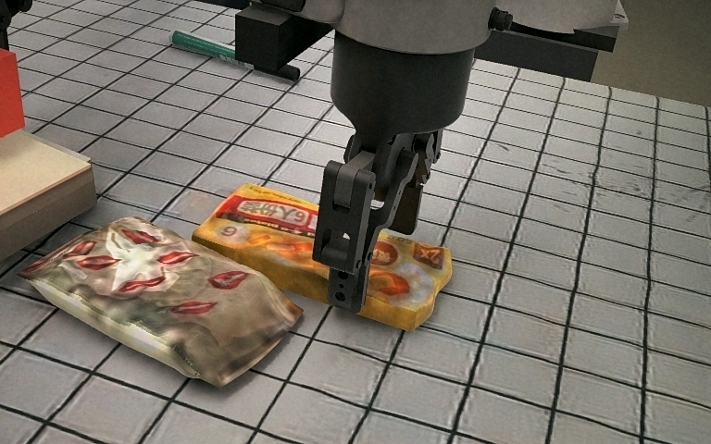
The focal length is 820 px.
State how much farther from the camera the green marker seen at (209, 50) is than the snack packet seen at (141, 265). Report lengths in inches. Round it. 13 inches
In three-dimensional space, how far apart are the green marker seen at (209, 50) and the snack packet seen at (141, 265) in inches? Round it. 15 inches
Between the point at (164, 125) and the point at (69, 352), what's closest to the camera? The point at (69, 352)
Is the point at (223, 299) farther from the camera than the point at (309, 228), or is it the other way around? The point at (309, 228)
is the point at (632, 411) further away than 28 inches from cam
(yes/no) No
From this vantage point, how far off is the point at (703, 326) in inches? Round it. 20 inches
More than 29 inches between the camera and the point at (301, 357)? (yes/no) No
